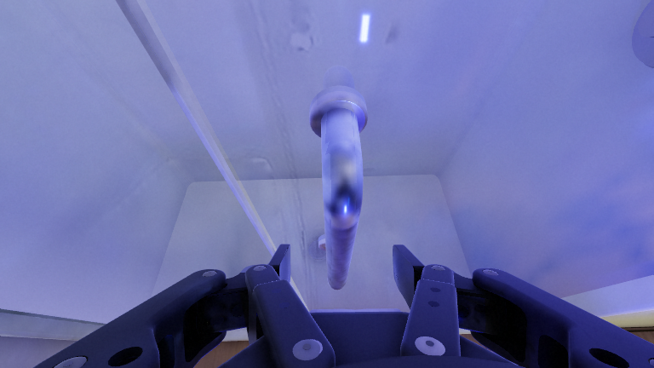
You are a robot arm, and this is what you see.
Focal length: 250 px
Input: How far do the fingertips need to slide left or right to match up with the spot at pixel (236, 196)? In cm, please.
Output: 8.5cm to the left
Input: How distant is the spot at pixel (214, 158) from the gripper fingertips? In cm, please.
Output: 10.7cm
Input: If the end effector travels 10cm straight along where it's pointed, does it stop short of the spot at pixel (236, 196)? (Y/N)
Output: N
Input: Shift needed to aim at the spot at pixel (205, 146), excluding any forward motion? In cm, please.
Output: 8.6cm to the left, then 6.9cm up
